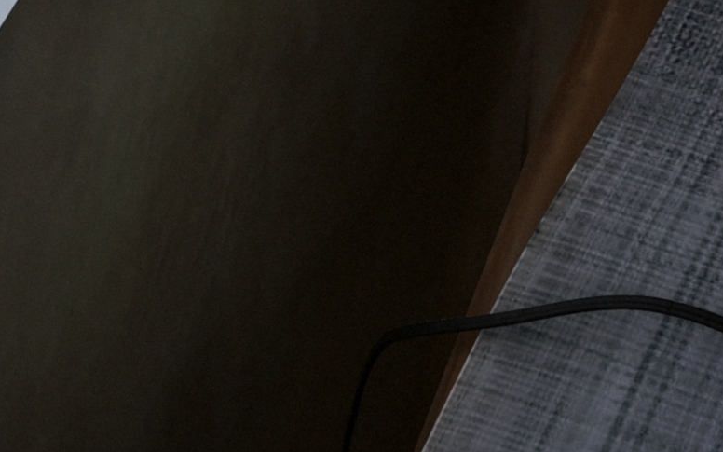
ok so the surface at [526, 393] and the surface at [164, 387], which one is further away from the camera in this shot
The surface at [164, 387].
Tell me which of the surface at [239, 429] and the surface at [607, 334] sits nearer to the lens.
The surface at [607, 334].
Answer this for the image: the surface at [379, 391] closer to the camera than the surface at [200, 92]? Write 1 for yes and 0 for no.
0
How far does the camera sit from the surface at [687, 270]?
About 51.1 centimeters.
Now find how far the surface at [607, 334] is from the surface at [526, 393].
About 2.5 centimeters.
